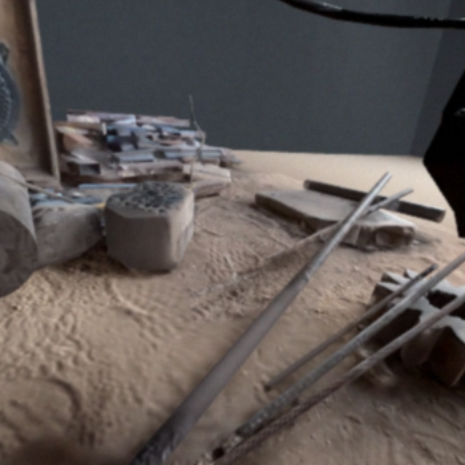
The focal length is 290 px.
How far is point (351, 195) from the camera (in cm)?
88.6
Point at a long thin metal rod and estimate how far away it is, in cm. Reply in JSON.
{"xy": [160, 449], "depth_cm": 23.2}
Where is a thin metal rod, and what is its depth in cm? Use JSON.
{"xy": [239, 453], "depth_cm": 25.2}
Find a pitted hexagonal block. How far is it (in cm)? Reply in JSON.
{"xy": [154, 214], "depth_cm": 47.5}
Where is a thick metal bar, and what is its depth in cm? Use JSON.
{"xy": [420, 211], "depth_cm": 74.7}
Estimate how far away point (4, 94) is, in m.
0.631
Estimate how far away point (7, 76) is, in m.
0.624
